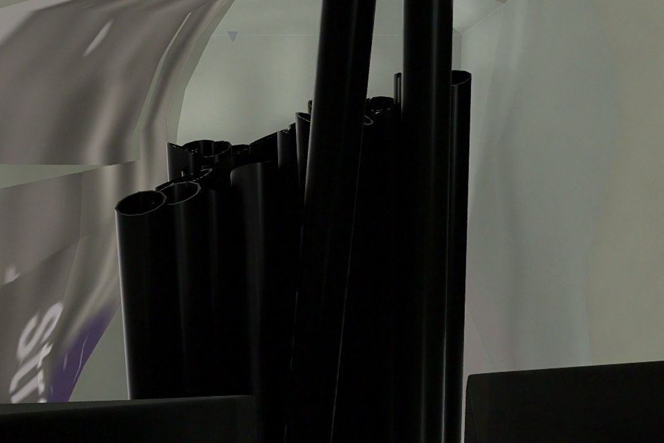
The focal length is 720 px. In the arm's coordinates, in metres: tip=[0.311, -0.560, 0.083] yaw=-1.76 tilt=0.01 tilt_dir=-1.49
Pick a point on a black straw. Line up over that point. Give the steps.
Black straw: at (352, 18)
Going straight down, the gripper lands at: (356, 345)
Error right in the image ≈ -0.001 m
Error up in the image ≈ 0.058 m
Image right, in the arm's axes = (cos(yaw), sin(yaw)) = (cos(-1.76), sin(-1.76)) = (-0.188, -0.982)
Image up, in the arm's axes = (-sin(yaw), cos(yaw)) = (0.982, -0.188)
Move = error right × image right + error up × image up = -0.001 × (-0.188, -0.982) + 0.058 × (0.982, -0.188) = (0.057, -0.010) m
New position = tip + move = (0.311, -0.560) + (0.057, -0.010) = (0.368, -0.570) m
Length of the move = √(0.057² + (-0.010)²) = 0.058 m
Lined up before moving (within 0.02 m)? 0.058 ≥ 0.02, so no
